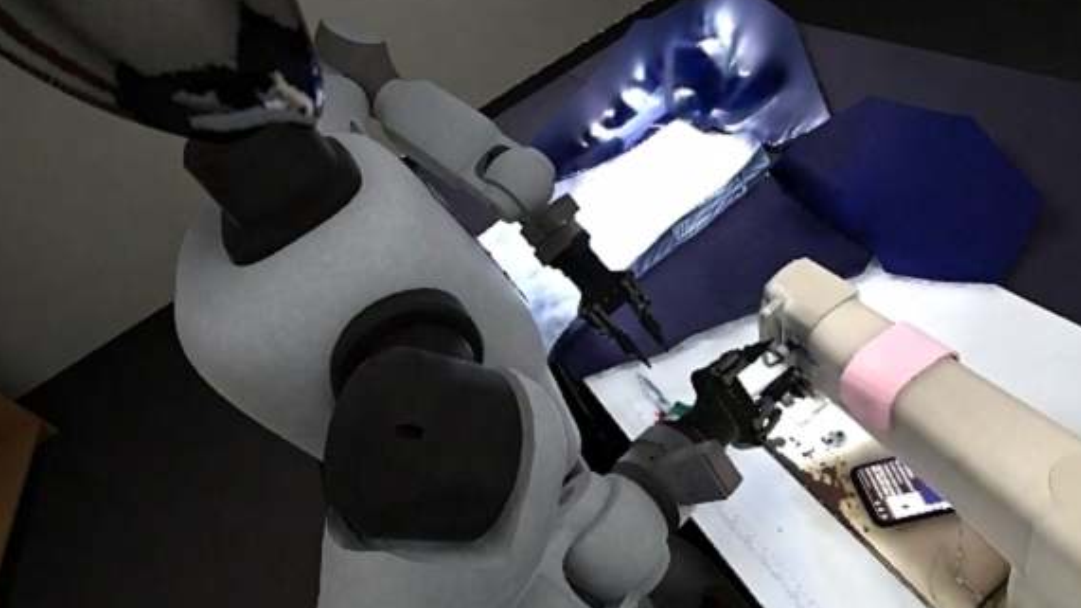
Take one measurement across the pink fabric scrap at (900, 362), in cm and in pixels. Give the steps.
True span: about 10.4 cm
Edges: (850, 412), (929, 335)
Span in the image = sqrt((929 - 850)^2 + (412 - 335)^2) = 110 px
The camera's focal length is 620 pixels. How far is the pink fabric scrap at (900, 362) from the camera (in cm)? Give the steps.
Depth = focal length * true span / span in the image = 620 * 10.4 / 110 = 58.6 cm
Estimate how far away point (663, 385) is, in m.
0.974
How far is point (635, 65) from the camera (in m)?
1.617
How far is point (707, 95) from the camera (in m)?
1.444
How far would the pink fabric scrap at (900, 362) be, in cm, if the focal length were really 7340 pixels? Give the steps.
Depth = focal length * true span / span in the image = 7340 * 10.4 / 110 = 694.0 cm
